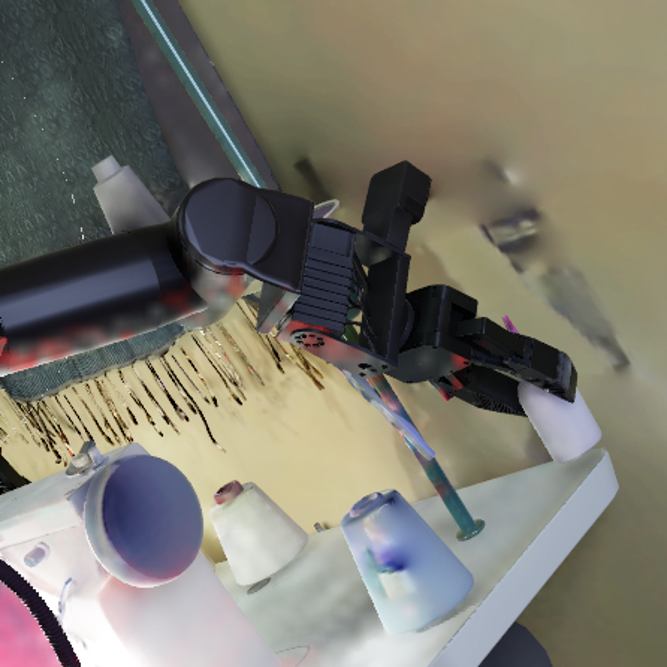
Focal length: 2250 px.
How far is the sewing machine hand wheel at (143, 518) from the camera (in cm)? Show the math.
True size ≈ 10.2 cm
Endpoints: (143, 454), (143, 587)
Size in the image = 587 - 454 = 133 px
Distance from the camera = focal length × true size / size in the image = 2250 × 10.2 / 133 = 172.6 cm
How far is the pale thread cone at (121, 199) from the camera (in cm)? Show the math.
True size ≈ 4.3 cm
Endpoints: (103, 212), (143, 185)
Size in the image = √((143 - 103)² + (212 - 185)²) = 48 px
Distance from the camera = focal length × true size / size in the image = 2250 × 4.3 / 48 = 201.6 cm
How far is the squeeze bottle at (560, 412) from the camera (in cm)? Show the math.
True size ≈ 4.6 cm
Endpoints: (535, 427), (583, 399)
Size in the image = √((583 - 535)² + (427 - 399)²) = 56 px
Distance from the camera = focal length × true size / size in the image = 2250 × 4.6 / 56 = 184.8 cm
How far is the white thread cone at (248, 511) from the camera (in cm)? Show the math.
True size ≈ 9.7 cm
Endpoints: (233, 480), (278, 570)
Size in the image = √((278 - 233)² + (570 - 480)²) = 101 px
Distance from the camera = focal length × true size / size in the image = 2250 × 9.7 / 101 = 216.1 cm
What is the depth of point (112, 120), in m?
1.990
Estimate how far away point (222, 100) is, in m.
1.930
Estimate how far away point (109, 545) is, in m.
1.681
